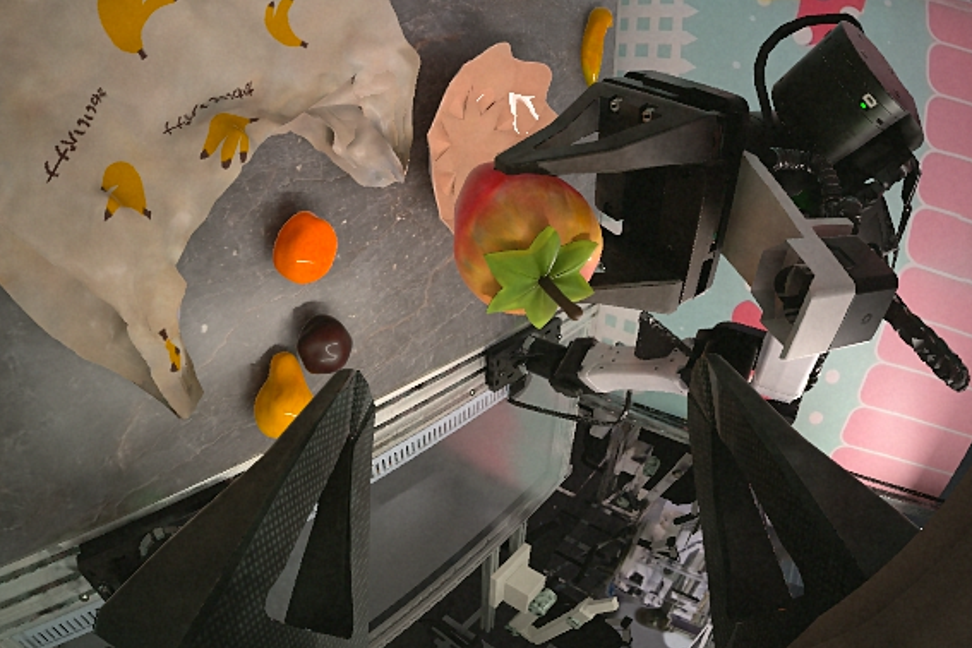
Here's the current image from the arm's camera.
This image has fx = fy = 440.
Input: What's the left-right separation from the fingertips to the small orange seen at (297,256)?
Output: It comes to 7.0 inches to the left.
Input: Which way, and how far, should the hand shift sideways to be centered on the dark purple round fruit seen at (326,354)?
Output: Maybe 6.9 inches to the left.
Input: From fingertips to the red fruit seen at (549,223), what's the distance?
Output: It measures 2.2 inches.
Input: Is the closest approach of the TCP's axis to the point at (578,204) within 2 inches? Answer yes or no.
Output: Yes
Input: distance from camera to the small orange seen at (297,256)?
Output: Roughly 13.0 inches.
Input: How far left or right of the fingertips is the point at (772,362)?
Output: 9.3 inches to the right or so.
